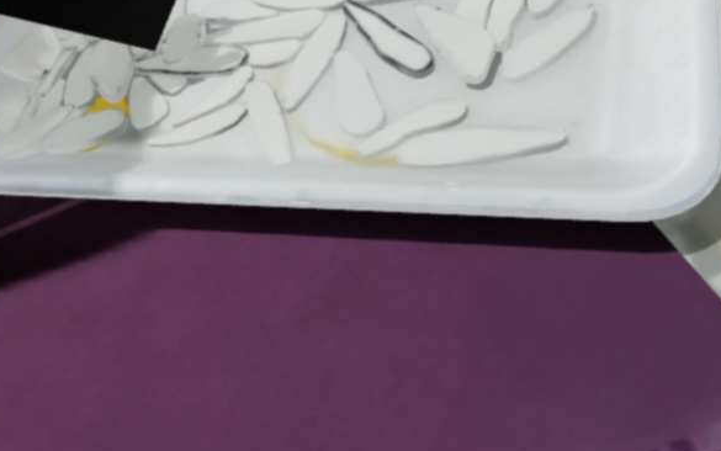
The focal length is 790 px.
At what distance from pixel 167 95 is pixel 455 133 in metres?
0.119

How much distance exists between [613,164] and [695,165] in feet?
0.088

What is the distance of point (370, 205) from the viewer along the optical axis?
0.227 metres

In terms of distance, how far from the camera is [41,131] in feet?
0.983

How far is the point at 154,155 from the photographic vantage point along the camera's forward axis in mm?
287

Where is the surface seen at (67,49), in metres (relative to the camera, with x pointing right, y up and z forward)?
(-0.126, 0.075, 0.340)

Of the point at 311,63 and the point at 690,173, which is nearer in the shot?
the point at 690,173

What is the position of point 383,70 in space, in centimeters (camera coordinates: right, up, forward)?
(0.8, 5.6, 28.2)

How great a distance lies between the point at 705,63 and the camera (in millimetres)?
225

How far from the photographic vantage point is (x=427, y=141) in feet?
0.832

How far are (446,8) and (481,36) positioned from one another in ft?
0.101

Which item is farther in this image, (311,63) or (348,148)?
(311,63)

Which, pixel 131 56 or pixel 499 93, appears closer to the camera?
pixel 499 93

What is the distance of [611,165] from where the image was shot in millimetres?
228

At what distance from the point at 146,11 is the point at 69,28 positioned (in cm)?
2.6

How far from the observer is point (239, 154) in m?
0.276

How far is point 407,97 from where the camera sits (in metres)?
0.271

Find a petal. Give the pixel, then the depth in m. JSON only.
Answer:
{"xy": [199, 133], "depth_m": 0.285}
